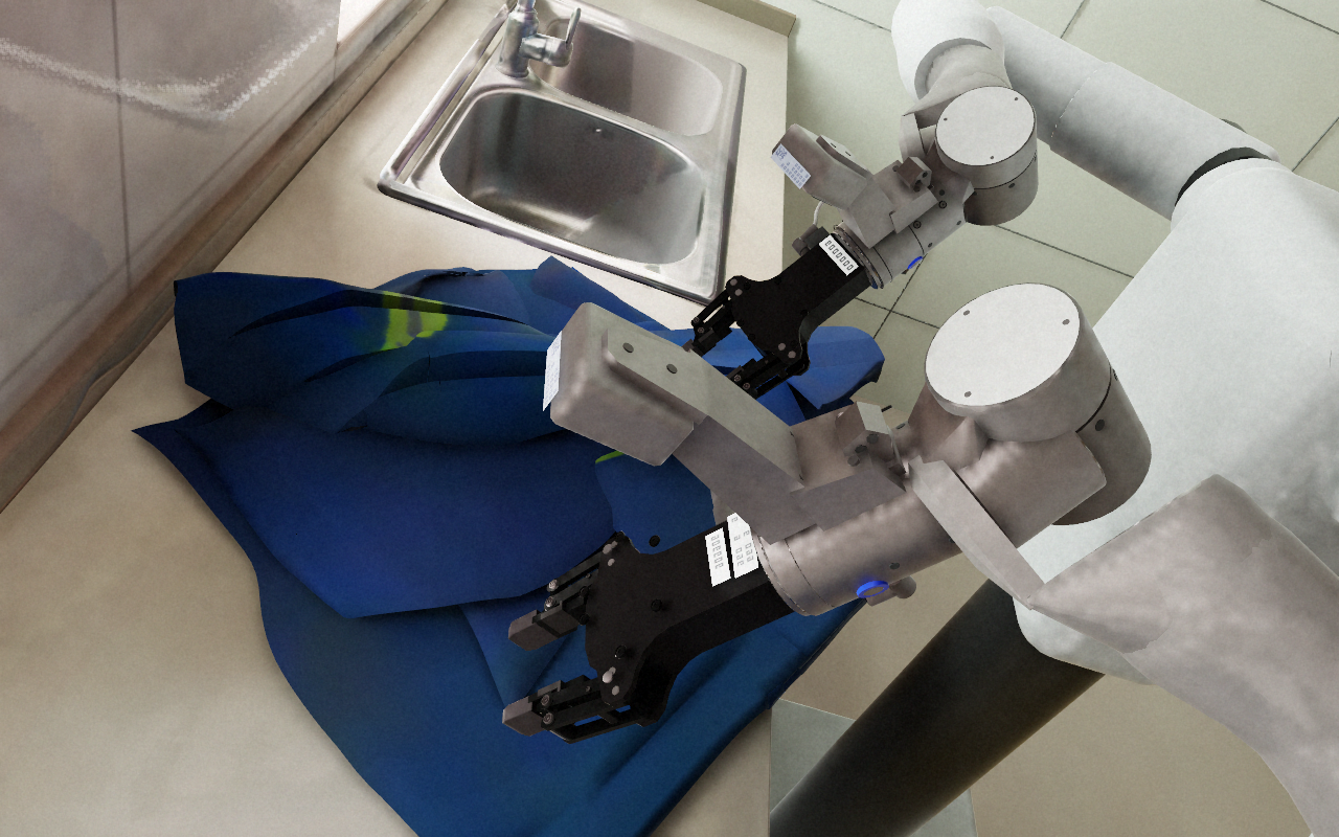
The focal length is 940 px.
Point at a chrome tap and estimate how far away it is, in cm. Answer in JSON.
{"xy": [538, 47], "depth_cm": 135.6}
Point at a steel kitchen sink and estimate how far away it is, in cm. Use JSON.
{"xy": [604, 186], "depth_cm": 146.2}
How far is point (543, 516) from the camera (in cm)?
75.5
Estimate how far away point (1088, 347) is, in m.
0.329
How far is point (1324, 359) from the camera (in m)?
0.546
